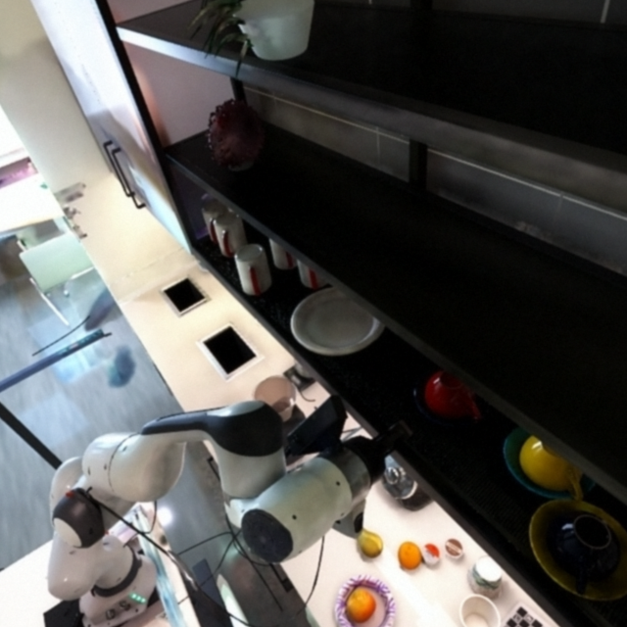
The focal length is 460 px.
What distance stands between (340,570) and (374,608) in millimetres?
141

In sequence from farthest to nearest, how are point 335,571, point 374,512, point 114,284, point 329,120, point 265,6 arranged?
point 114,284 > point 374,512 > point 335,571 > point 329,120 > point 265,6

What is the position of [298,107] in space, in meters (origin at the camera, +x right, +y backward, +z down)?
(-0.040, -1.153, -0.523)

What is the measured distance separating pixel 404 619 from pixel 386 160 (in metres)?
1.16

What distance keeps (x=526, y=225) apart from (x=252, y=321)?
4.874 ft

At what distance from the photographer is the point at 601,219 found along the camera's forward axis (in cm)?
67.8

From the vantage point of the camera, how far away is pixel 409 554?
1281 millimetres

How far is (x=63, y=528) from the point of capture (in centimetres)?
78.5

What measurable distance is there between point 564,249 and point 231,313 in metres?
1.63

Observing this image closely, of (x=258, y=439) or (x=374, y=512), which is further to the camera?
(x=374, y=512)

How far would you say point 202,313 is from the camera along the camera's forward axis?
2.20 m

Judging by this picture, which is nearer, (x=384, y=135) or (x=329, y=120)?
(x=384, y=135)

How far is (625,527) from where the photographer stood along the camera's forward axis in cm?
72.1

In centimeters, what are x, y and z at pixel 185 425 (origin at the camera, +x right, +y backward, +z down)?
(-18.9, -66.8, 16.5)

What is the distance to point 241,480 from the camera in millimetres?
611

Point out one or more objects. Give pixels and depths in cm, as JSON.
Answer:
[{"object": "white mug", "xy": [253, 255], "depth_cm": 116.6}, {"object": "potted plant", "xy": [283, 25], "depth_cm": 56.5}]

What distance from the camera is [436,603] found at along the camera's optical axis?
1239 mm

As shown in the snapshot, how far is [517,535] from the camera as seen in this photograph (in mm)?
730
